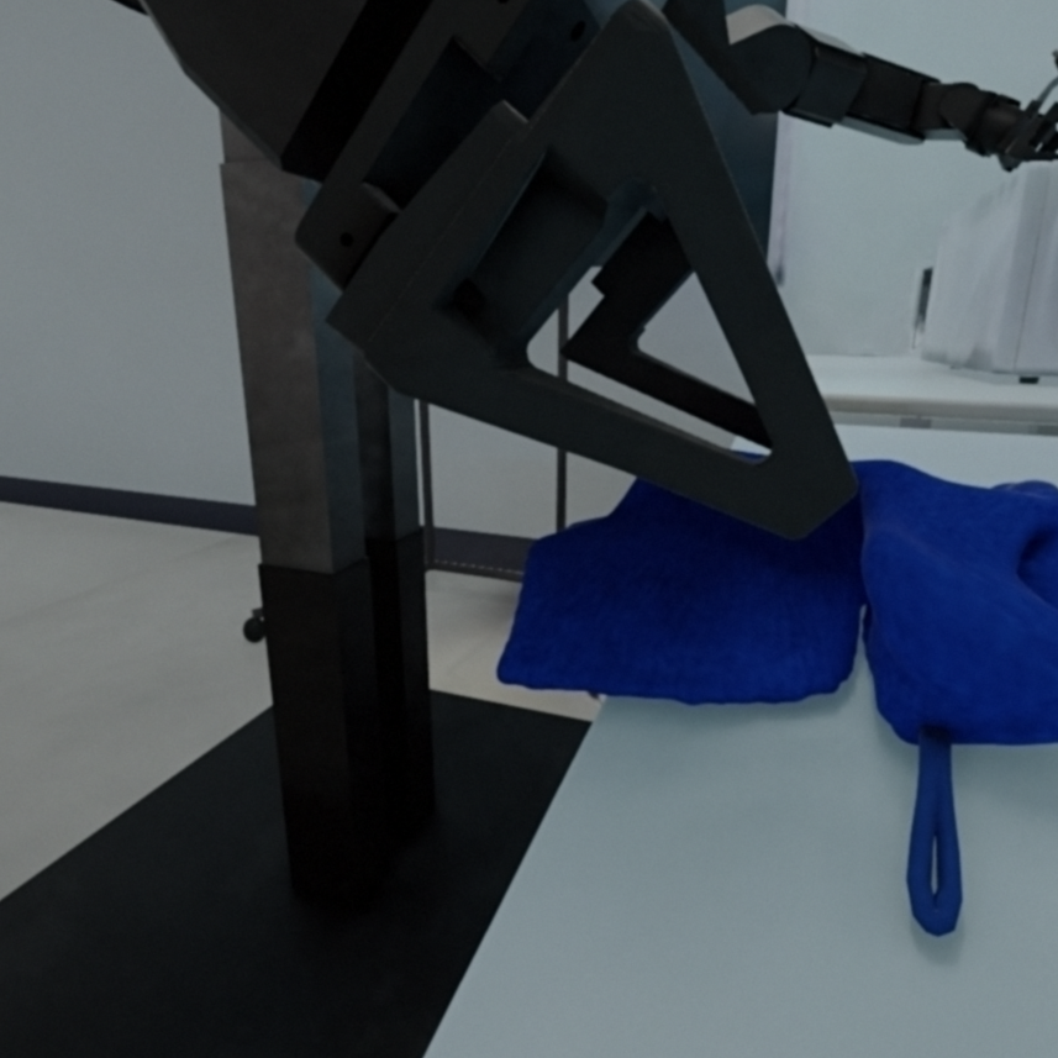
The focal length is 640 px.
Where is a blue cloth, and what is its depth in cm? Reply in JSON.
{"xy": [667, 574], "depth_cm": 15.4}
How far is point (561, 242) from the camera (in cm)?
10.0
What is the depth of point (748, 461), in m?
0.11
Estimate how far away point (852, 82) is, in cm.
81.5
